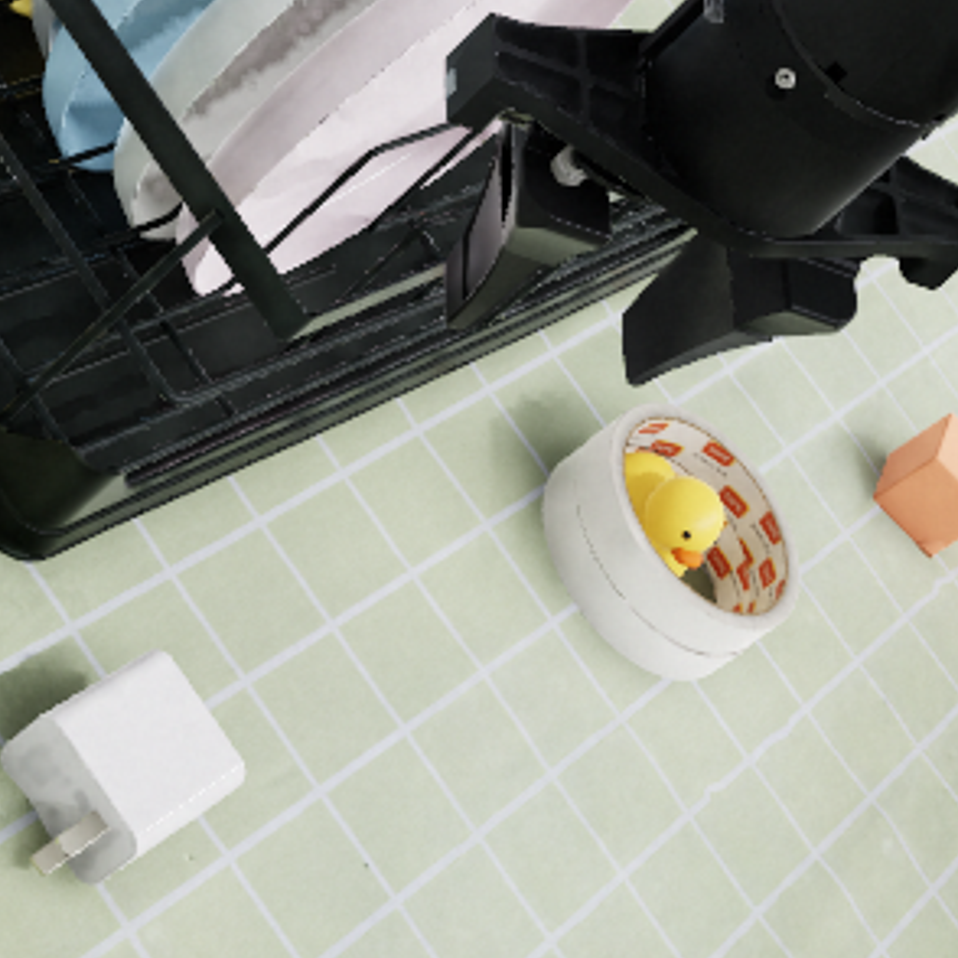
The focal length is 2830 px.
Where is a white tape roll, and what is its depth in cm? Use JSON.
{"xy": [767, 516], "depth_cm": 101.1}
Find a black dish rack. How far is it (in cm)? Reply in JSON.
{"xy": [167, 135], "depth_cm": 74.8}
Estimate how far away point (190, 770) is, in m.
0.768
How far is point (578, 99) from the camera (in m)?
0.661
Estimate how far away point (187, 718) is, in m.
0.778
